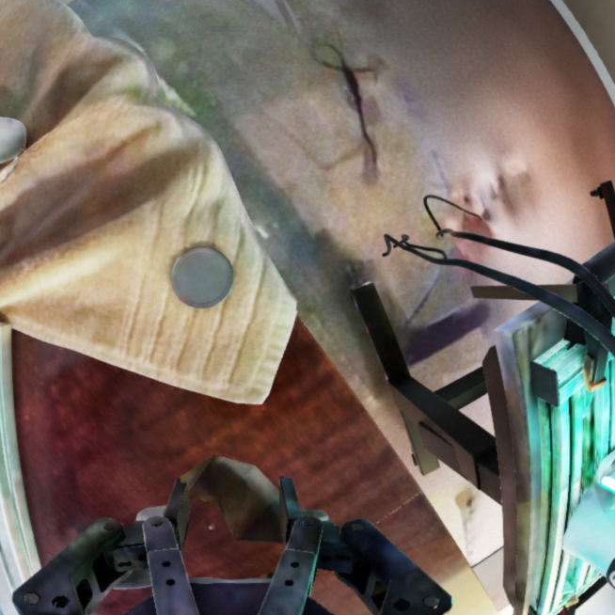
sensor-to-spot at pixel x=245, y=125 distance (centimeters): 96.2
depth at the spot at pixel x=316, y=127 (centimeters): 99.8
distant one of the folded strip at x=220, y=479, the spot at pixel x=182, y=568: folded strip at x=220, y=479
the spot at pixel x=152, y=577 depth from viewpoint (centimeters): 8.3
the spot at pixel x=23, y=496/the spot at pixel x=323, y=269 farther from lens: spot at pixel x=323, y=269
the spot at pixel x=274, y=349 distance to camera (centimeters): 25.1
